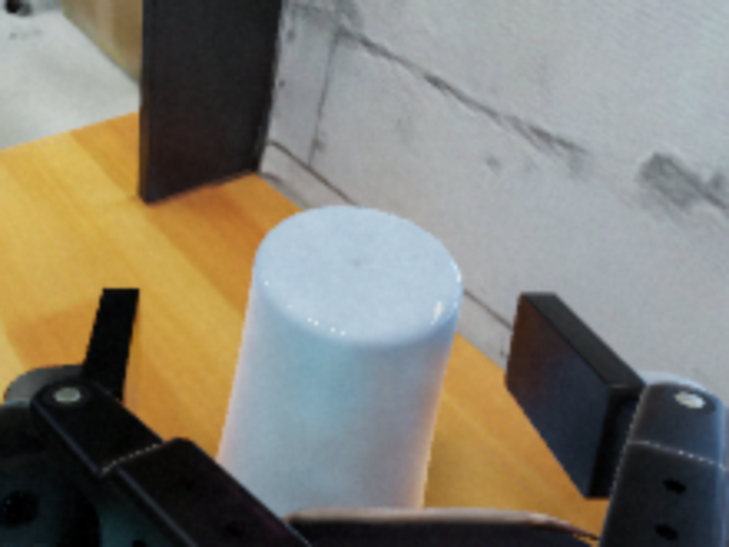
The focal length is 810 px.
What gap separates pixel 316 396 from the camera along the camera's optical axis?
0.481 ft

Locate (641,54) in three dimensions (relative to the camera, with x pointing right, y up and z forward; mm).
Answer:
(53, 45, 176)

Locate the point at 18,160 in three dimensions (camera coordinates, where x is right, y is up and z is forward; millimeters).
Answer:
(-125, 40, 269)

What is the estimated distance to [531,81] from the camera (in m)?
0.197

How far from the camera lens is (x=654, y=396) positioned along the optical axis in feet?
0.428

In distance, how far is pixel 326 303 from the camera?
0.466 feet

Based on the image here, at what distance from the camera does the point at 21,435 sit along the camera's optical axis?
4.29 inches

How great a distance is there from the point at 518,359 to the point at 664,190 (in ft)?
0.158

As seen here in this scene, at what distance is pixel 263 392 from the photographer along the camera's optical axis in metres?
0.154

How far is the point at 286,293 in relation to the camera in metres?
0.142

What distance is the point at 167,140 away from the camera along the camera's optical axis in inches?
9.90

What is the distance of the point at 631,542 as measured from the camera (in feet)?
0.306

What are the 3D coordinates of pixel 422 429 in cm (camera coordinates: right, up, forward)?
(0.9, -2.9, 16.2)
